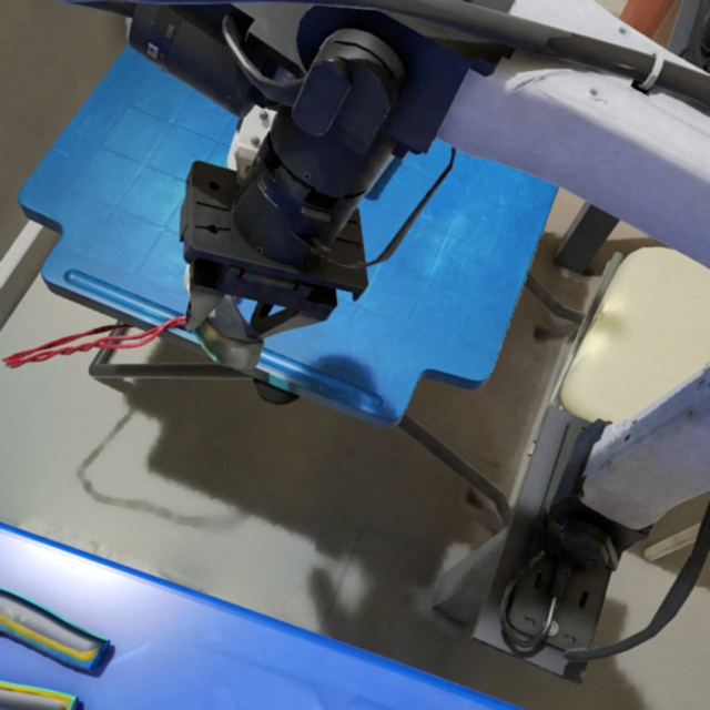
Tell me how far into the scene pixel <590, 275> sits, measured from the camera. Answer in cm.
140.5cm

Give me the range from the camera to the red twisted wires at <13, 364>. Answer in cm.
86.6cm

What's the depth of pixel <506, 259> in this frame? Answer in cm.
83.2cm

